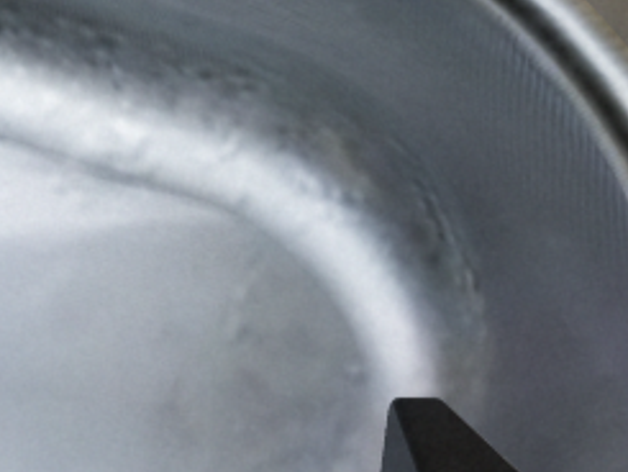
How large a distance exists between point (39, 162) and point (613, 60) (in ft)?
0.699

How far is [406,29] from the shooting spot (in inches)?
10.49

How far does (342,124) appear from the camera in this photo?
381 mm

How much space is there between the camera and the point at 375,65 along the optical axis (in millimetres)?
321

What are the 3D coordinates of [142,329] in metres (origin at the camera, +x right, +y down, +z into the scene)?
(-0.052, 0.029, 0.399)

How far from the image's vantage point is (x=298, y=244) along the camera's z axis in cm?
40.0

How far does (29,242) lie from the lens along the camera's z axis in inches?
15.63

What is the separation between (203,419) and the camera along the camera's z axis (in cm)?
39.8

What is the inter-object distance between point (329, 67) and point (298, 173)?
0.045 meters

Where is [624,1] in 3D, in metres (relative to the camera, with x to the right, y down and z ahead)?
(0.050, -0.038, 0.227)

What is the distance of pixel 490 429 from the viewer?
371mm

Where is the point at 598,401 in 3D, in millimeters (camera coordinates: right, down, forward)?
(61, 36, 294)

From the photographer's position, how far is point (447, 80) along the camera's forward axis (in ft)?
0.931

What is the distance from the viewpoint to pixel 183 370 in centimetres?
39.9
